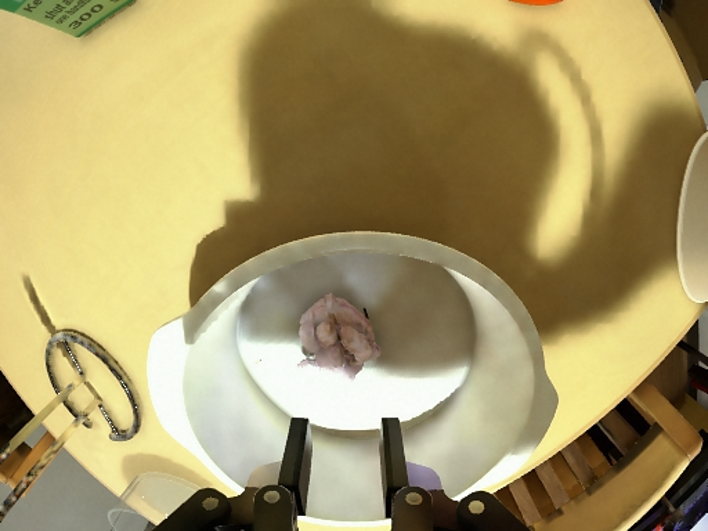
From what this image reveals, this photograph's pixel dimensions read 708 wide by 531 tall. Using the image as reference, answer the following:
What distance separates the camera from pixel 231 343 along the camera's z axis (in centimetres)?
22.0

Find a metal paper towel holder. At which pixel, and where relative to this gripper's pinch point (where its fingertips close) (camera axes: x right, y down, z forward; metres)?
(72, 427), offset (-0.261, 0.081, 0.075)

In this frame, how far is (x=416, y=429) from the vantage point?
0.25 metres

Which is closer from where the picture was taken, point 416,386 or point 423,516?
point 423,516

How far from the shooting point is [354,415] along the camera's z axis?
0.826 ft

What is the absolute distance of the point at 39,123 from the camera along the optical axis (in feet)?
0.60

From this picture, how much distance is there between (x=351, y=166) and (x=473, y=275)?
11.0cm

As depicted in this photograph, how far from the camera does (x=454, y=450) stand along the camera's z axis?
0.691 ft

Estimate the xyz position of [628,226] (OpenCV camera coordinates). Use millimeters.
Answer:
(239, -34, 217)

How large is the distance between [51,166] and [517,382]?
394 millimetres

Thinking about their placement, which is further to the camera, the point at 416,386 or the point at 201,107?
the point at 416,386

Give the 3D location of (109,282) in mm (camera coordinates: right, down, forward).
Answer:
(-203, 14, 223)

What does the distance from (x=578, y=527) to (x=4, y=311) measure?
74.2 cm

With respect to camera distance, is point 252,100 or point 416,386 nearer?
point 252,100

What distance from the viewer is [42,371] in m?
0.25

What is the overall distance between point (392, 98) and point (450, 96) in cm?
3.9

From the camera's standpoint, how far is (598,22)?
17.0 centimetres

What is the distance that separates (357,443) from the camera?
256mm

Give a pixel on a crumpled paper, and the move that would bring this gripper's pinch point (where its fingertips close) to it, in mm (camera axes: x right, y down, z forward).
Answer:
(343, 331), offset (-3, -32, 69)
